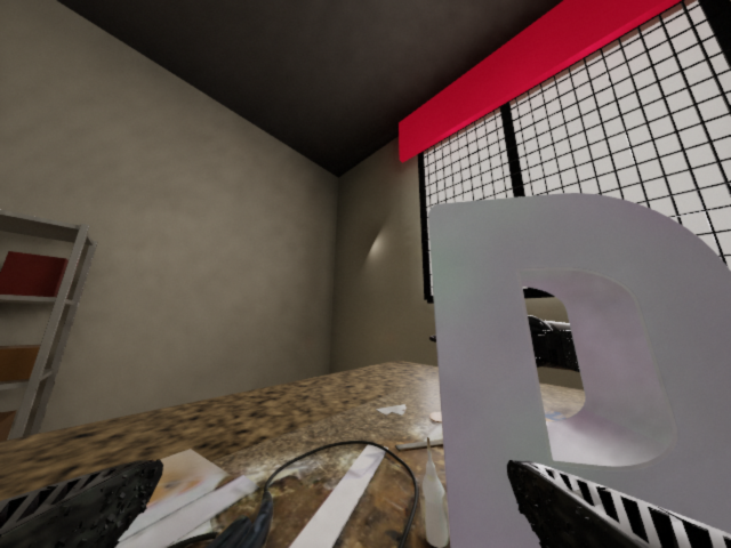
Query: Which is closer to where the photo was taken from, the spot at x=647, y=451 or the black cord near x=411, y=514?
Result: spot at x=647, y=451
Query: What distance is there between the short white strip near x=359, y=476 and the black cord near x=411, y=514 in centimeters? A rough figure will do. Number only.
Result: 12
Query: I want to know how far the short white strip near x=359, y=476 is from the camera. Answer in centimeters. A rough figure will do. Number only.
Result: 41
Query: What depth does the camera see the spot at x=559, y=446 at in centimeters? A rough figure will do. Number only.
Result: 11
Query: depth of the spot at x=460, y=456
Answer in centimeters. A rough figure will do. Number only.
Result: 10
Query: Which lies at the greater depth: the spot at x=599, y=411 or the spot at x=159, y=411?
Result: spot at x=159, y=411
Query: Estimate the distance between the camera and the spot at x=246, y=525. Answer in centimeters. A rough figure will do. Number only.
Result: 29
